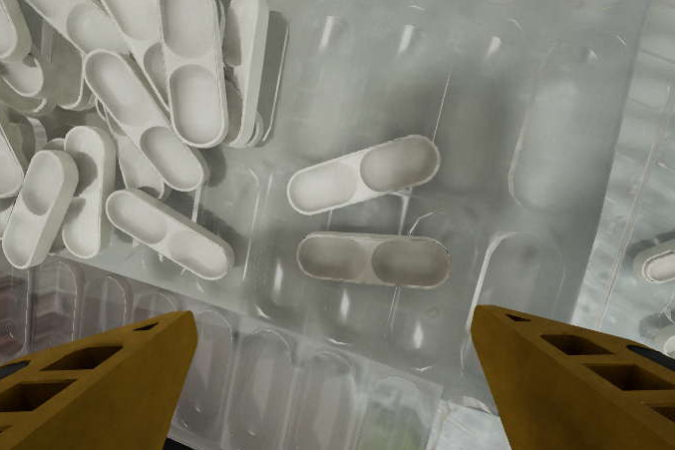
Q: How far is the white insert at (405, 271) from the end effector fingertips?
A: 1.4 in.
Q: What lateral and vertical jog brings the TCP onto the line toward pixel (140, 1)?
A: 3.0 in left; 4.2 in up.
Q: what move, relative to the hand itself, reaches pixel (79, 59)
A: 5.0 in left; 3.4 in up; 3.1 in forward.
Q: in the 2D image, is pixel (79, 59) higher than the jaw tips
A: Yes.
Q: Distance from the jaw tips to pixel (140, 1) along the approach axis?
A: 2.3 in.
